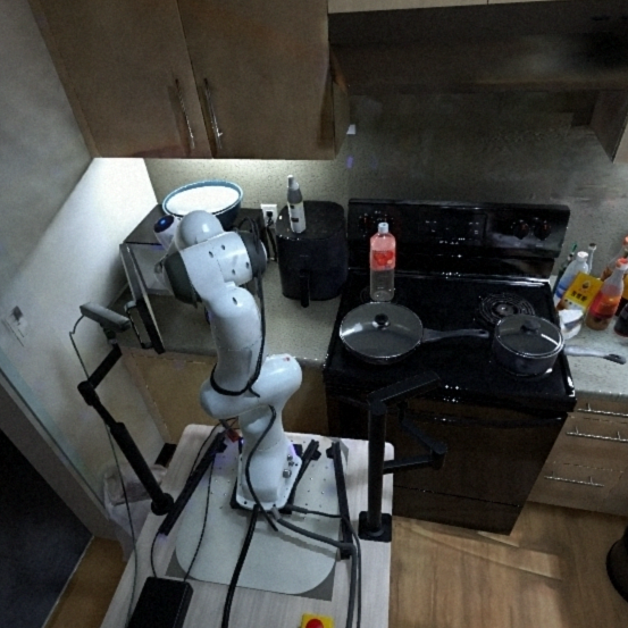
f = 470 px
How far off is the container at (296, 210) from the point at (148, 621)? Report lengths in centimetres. About 127 centimetres
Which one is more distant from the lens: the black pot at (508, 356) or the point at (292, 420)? The point at (292, 420)
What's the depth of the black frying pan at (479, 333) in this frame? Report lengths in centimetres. About 147 centimetres
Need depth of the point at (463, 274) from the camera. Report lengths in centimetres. About 183 centimetres
